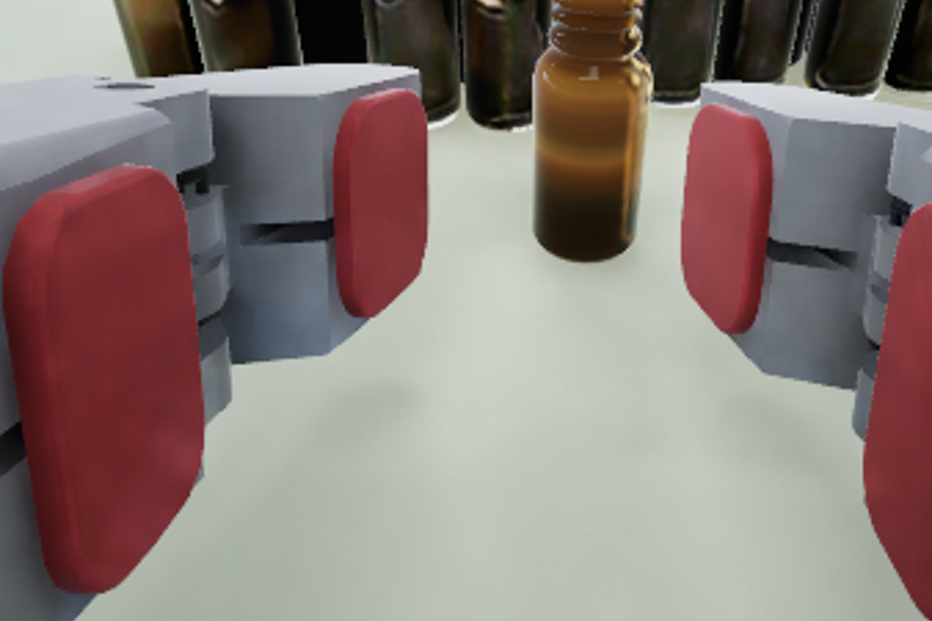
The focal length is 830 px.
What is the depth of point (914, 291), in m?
0.07
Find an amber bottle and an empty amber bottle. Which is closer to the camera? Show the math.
Amber bottle: pixel (257, 37), depth ≈ 20.0 cm
Empty amber bottle: pixel (583, 186), depth ≈ 16.6 cm
Compare the depths: 16.6 < 20.0
Closer: empty amber bottle
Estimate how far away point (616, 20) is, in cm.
15.1
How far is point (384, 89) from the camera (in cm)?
12.0
